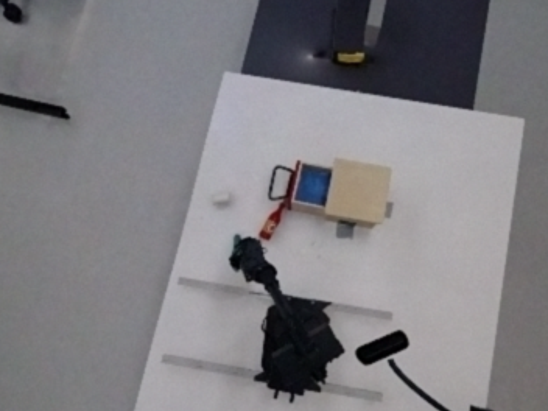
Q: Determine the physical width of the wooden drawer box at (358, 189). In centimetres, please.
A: 15.0
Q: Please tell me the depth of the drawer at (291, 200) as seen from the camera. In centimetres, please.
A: 95.1
